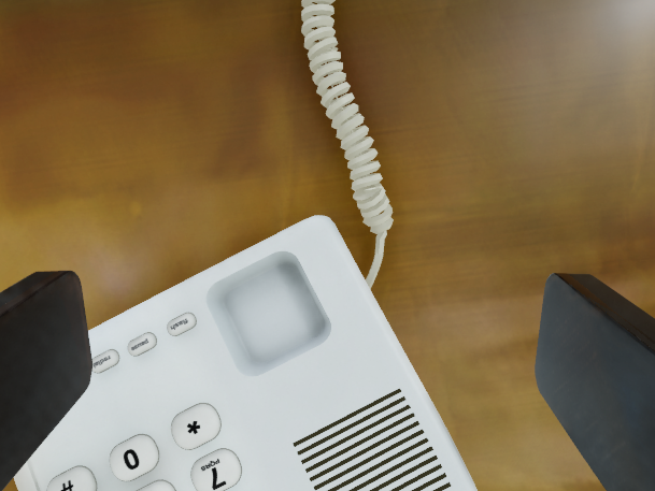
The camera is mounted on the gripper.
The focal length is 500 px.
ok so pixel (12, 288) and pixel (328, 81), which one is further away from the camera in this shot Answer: That would be pixel (328, 81).
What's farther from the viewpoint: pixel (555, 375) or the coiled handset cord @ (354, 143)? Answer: The coiled handset cord @ (354, 143), I'd say.
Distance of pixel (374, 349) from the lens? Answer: Roughly 7.4 inches.
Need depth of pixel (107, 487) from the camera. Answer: Somewhere near 7.7 inches.
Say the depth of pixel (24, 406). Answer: That's 2.7 inches.
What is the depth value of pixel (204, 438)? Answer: Approximately 7.5 inches.
